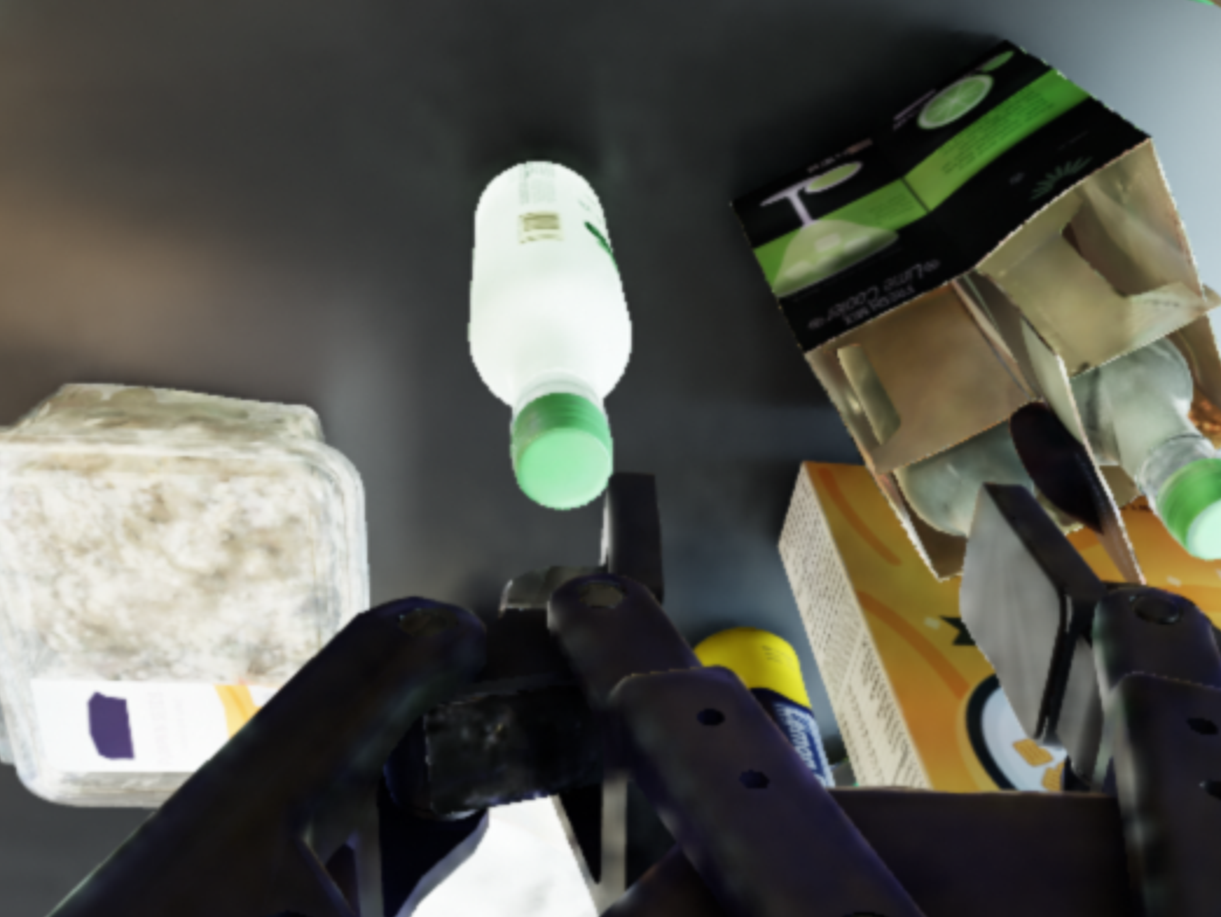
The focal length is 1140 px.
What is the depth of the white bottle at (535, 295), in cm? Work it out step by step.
Real span: about 4.5 cm
Endpoints: (470, 302), (622, 287)
Apparent span = sqrt((622 - 470)^2 + (302 - 287)^2) = 153 px
Depth = focal length * real span / apparent span = 1140 * 4.5 / 153 = 33.5 cm
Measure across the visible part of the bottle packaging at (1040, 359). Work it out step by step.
Real span: about 15.8 cm
Endpoints: (902, 110), (1122, 507)
Apparent span = sqrt((1122 - 902)^2 + (507 - 110)^2) = 454 px
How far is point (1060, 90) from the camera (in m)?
0.36
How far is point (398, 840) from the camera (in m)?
0.12
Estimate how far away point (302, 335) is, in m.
0.44
